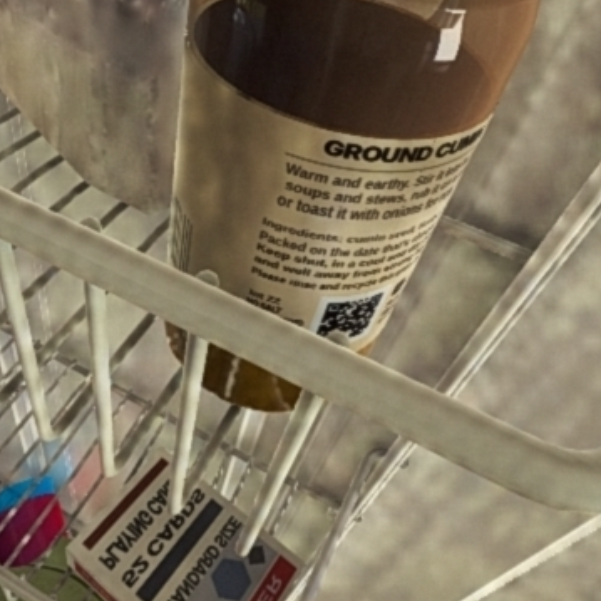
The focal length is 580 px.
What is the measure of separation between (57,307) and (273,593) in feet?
0.600

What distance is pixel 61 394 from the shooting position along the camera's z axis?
39.0 centimetres

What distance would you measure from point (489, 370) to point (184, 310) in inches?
7.25

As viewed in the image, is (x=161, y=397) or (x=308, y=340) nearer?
(x=308, y=340)

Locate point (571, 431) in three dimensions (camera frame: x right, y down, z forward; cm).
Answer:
(9.4, 4.5, 22.1)

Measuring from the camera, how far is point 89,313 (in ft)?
0.211

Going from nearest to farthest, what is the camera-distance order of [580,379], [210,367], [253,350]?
[253,350] < [210,367] < [580,379]

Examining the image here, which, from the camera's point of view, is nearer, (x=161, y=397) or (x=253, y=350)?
(x=253, y=350)

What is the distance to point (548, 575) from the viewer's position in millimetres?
309

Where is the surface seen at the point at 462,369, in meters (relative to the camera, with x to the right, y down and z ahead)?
(0.047, 0.020, 0.181)

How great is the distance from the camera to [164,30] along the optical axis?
11.9cm

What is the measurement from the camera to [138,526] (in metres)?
0.262

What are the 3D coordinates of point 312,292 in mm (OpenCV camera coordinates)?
(1, -1, 85)

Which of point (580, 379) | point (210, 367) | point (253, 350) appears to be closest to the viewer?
point (253, 350)

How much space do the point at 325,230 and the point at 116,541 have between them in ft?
0.755

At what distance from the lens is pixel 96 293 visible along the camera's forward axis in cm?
6.2

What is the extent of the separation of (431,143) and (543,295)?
13.2 centimetres

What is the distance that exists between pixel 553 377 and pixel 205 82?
0.576ft

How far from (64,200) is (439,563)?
27.7 cm

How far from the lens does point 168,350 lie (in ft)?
0.982

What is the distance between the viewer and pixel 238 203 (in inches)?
2.99

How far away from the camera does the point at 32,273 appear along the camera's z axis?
310 mm
